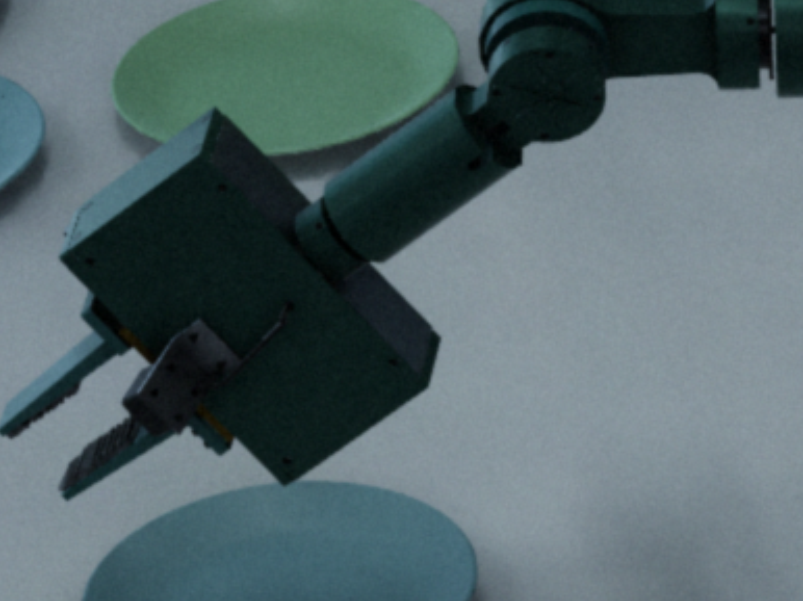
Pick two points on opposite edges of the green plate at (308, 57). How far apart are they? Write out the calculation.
Actual size: about 18.3 cm
Opposite edges: (110, 92), (459, 48)
Size in the image = sqrt((459 - 110)^2 + (92 - 48)^2) = 352 px
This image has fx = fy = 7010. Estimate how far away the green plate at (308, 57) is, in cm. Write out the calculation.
Distance from the camera = focal length * actual size / size in the image = 7010 * 18.3 / 352 = 364.4 cm
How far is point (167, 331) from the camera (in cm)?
309.8
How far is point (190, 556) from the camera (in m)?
3.270
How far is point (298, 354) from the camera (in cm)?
309.1
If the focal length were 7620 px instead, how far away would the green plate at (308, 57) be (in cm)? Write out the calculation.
Distance from the camera = focal length * actual size / size in the image = 7620 * 18.3 / 352 = 396.2 cm
